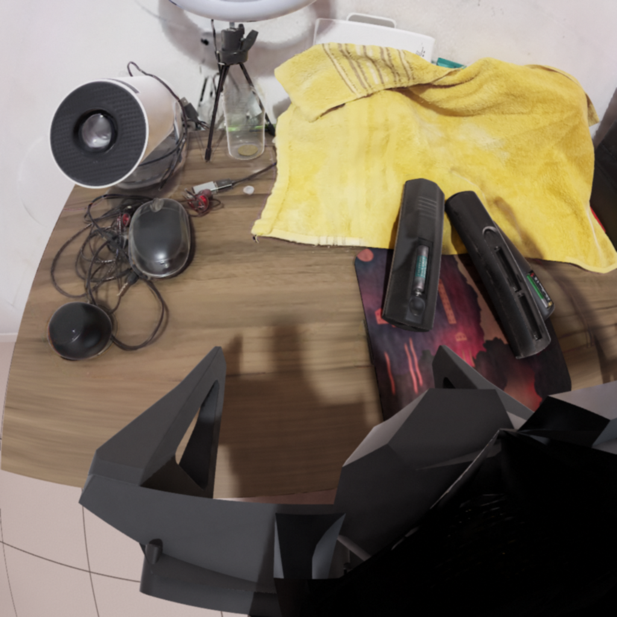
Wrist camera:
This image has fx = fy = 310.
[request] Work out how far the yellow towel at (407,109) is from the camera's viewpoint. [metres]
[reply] 0.316
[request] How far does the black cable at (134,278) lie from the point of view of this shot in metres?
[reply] 0.264
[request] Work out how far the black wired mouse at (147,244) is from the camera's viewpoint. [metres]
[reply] 0.256
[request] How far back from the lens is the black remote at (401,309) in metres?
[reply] 0.252
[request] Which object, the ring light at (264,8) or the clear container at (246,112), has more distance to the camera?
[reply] clear container
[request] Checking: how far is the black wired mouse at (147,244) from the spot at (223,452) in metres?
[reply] 0.190
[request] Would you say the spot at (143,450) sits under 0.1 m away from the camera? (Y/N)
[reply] Y
